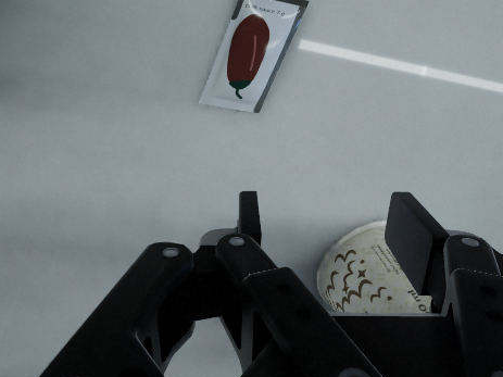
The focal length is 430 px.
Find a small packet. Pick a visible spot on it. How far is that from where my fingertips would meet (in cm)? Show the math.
Where the fingertips would meet: at (320, 210), depth ~ 17.1 cm
Small packet: at (273, 21), depth ~ 22.3 cm
Forward = object depth - fingertip depth = 22.3 - 17.1 = 5.2 cm
Right of the fingertips ~ -1.3 cm
Down from the fingertips ~ -9.7 cm
Total distance = sqrt(forward**2 + right**2 + down**2) = sqrt(5.2**2 + (-1.3)**2 + (-9.7)**2) = 11.1 cm
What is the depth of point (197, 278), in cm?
11.7
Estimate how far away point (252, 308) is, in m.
0.099
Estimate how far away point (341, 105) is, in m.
0.259
